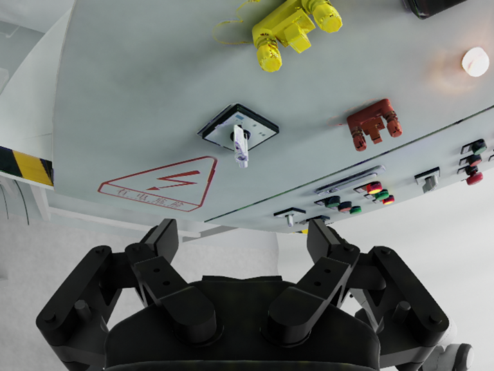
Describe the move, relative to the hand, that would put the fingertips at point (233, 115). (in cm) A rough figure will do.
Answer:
left 1 cm, up 8 cm and forward 5 cm
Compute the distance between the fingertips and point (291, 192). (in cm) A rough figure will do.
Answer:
approx. 24 cm
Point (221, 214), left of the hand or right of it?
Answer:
left
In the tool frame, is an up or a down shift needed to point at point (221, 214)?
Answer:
down
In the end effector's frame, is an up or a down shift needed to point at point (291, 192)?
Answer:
down
